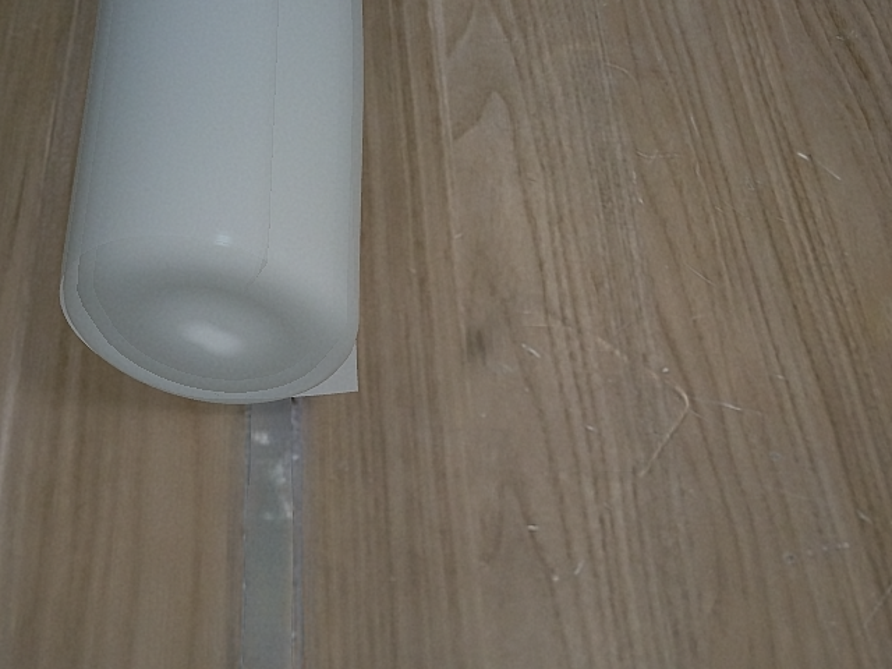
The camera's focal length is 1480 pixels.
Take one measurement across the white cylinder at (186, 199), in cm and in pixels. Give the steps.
Physical size ≈ 10.5 cm
Edge pixels: (71, 197), (360, 203)
Size in pixels = sqrt((360 - 71)^2 + (203 - 197)^2) = 289 px
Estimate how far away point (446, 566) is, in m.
0.532
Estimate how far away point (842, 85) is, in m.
0.721
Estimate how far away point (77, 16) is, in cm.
69.3
